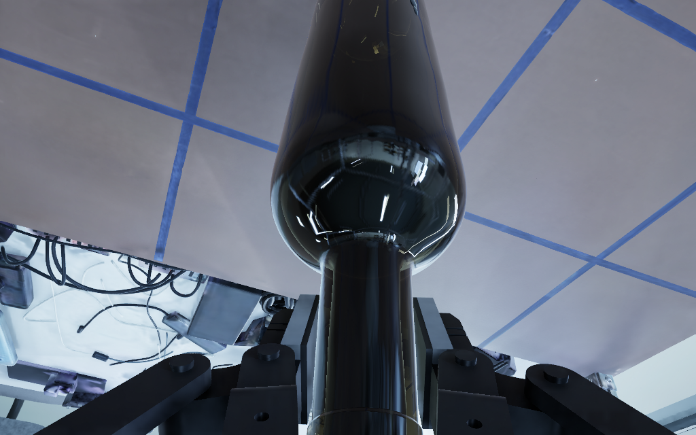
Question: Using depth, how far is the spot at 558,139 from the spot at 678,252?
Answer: roughly 24.3 cm

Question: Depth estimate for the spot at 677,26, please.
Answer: roughly 36.0 cm

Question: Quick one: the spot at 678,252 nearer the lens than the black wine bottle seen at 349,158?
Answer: nope

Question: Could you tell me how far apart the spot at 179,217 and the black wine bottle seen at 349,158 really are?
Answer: roughly 44.0 cm

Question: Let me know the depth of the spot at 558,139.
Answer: roughly 44.1 cm

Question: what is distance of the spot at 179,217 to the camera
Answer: roughly 54.1 cm

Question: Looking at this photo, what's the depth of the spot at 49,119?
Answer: roughly 44.8 cm

